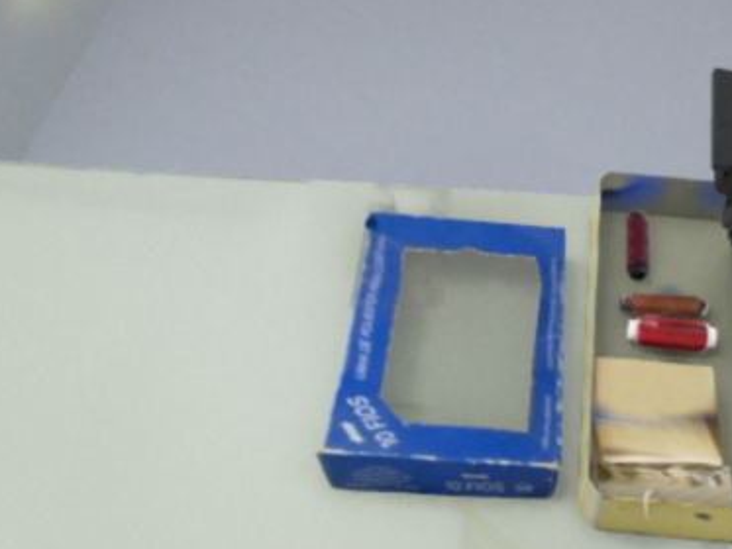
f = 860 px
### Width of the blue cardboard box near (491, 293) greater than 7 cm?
Yes

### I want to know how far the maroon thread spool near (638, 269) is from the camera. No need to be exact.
62 cm

